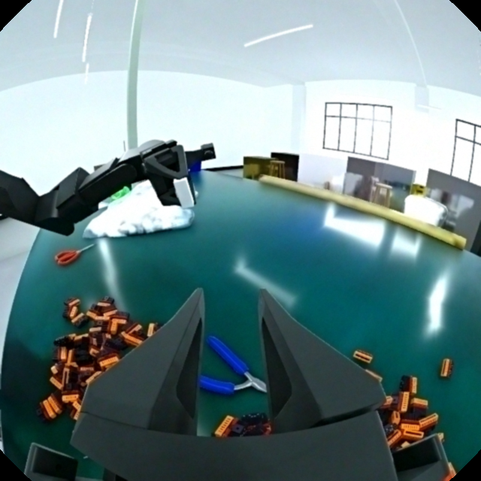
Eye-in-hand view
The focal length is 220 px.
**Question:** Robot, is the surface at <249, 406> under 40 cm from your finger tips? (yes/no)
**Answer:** yes

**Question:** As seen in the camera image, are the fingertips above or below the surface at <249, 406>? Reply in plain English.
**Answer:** The fingertips appear above the surface at <249, 406> in the camera image.

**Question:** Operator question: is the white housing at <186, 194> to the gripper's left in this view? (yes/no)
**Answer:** yes

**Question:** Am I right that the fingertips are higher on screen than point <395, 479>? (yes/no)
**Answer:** Yes.

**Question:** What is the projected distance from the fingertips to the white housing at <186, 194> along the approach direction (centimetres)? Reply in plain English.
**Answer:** Depth-wise, along the approach, the white housing at <186, 194> lies in front of the fingers by 21.5 cm.

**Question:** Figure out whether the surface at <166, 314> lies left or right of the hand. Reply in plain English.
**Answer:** To center on the surface at <166, 314>, the arm must translate left.

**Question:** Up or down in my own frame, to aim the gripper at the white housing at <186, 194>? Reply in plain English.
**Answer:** For pointing at the white housing at <186, 194>, the required vertical shift in the gripper's frame is down.

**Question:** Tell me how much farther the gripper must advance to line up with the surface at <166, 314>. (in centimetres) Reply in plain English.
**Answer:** The surface at <166, 314> lies ahead of the gripper tips, along the gripper axis, by 21.5 cm.

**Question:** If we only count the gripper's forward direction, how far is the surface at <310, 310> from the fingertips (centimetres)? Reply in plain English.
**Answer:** The approach depth from the fingertips to the surface at <310, 310> is about 22.2 cm.

